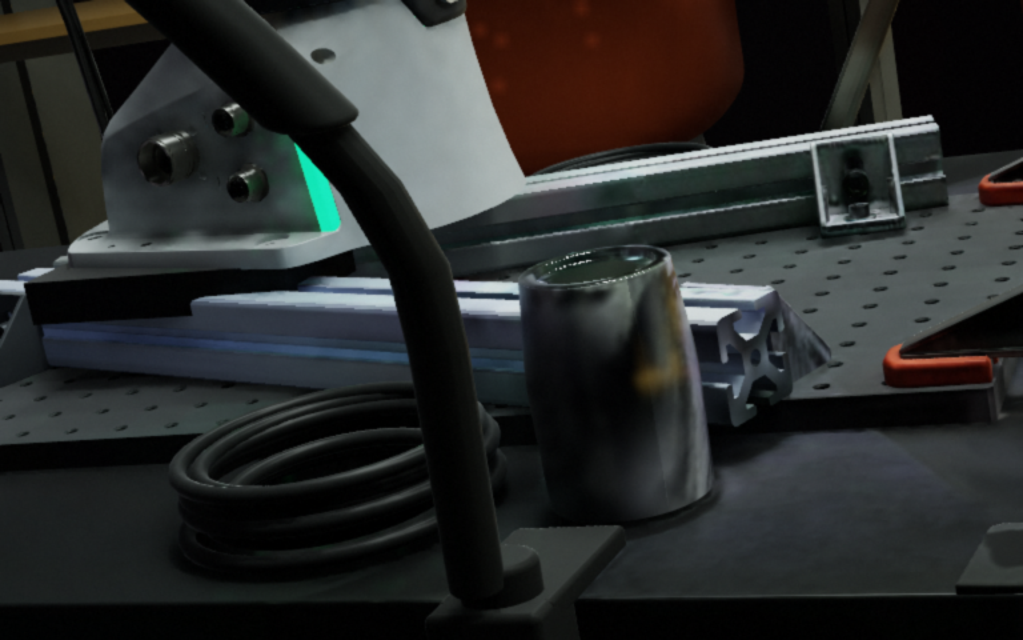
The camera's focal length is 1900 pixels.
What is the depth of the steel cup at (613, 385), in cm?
66.6
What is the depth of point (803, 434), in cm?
69.1
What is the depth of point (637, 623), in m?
0.578
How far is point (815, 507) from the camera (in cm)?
62.0
